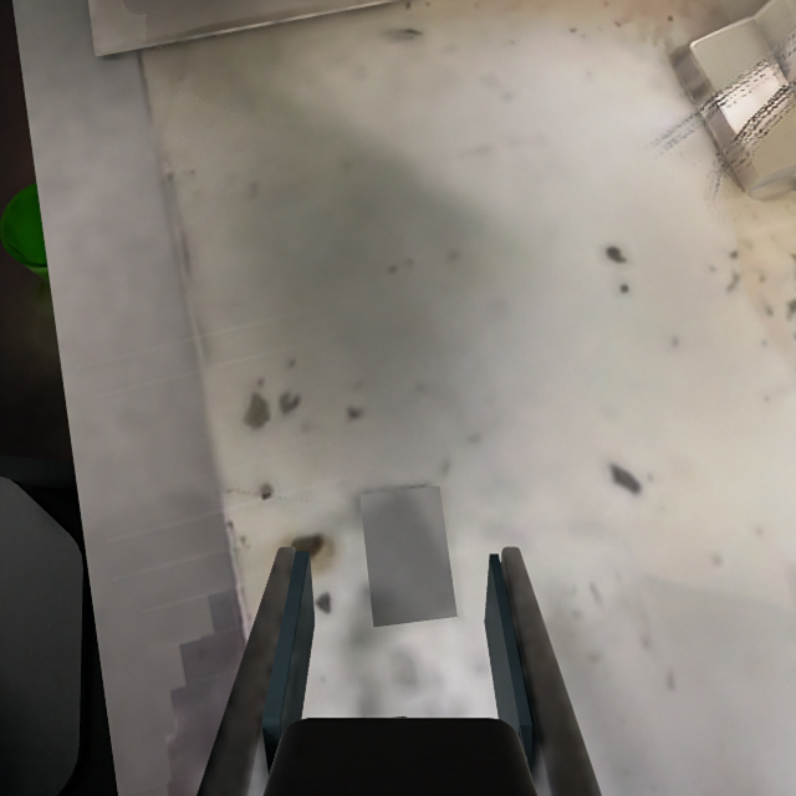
end-effector offset to pixel column 736, row 103 (cm; count left and up and forward as positive) = [-10.1, 9.1, 10.6]
claw tip to the grey rectangular slab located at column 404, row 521 distance (cm) = 2.6
pixel column 121, row 36 distance to camera (cm) = 22.3
range to pixel column 214, row 8 from gripper tips (cm) = 19.3
pixel column 121, row 36 vertical alignment error from the gripper's centerline, hand camera (cm; positive means up) = 10.9
